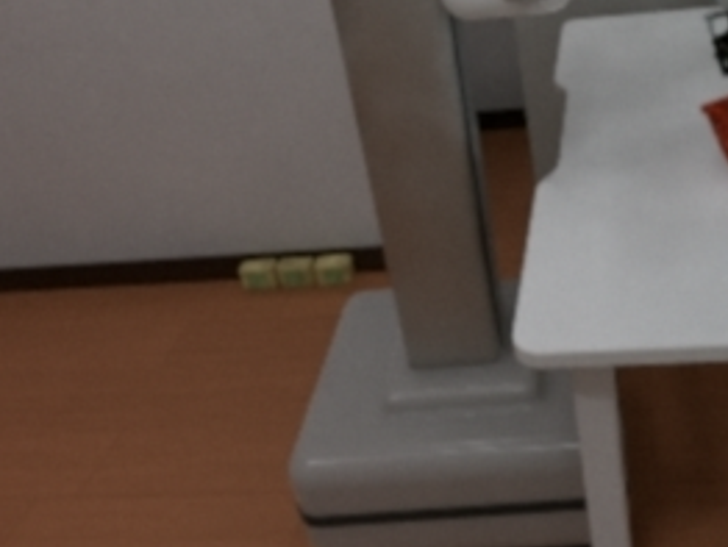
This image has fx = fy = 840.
Point (259, 18) or point (254, 301): which one is nearer the camera?
A) point (254, 301)
B) point (259, 18)
B
What's farther from the viewpoint: point (465, 417) or point (543, 109)?
A) point (465, 417)
B) point (543, 109)
B
Of the two, point (693, 465) and point (187, 390), which one is farther back?
A) point (693, 465)
B) point (187, 390)
B
What's the camera's distance to point (240, 70)?
A) 7 ft
B) 13 ft
A
How much is the distance from point (465, 417) to point (240, 70)?
A) 6 ft
B) 4 ft
B
How far are point (254, 301) and point (693, 465) from each other?
A) 4 ft
B) 2 ft
C) 1 ft
A
